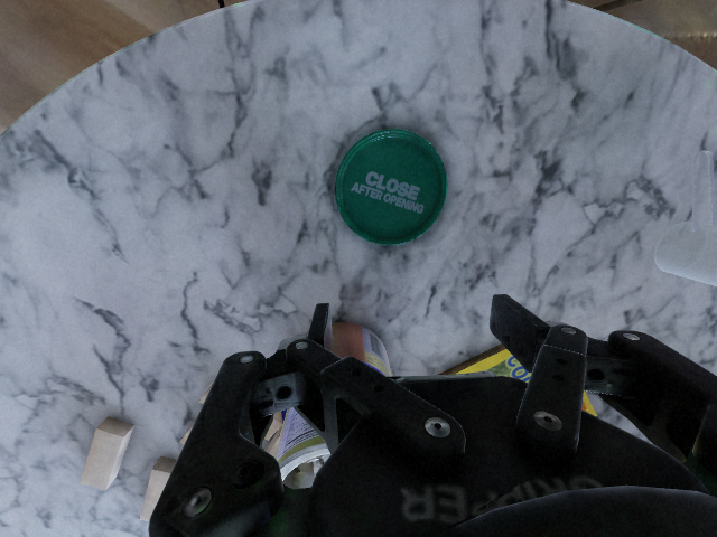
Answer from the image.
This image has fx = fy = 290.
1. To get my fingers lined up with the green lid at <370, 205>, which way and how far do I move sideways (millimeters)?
15 mm to the left.
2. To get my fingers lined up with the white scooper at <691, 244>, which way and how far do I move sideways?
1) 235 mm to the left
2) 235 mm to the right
2
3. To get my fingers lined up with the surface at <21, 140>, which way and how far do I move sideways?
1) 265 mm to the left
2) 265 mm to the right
1
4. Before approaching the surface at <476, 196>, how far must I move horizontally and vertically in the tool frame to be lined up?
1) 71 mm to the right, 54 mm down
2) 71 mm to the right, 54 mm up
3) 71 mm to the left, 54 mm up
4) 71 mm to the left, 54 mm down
2
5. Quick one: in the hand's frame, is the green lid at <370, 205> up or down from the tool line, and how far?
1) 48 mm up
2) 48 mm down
1
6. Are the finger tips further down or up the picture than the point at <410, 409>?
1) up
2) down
1
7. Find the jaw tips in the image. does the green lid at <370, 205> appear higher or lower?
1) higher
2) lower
1
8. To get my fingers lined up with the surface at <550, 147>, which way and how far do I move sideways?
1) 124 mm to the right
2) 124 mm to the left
1
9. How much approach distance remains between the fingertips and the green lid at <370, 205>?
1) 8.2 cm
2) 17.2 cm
1
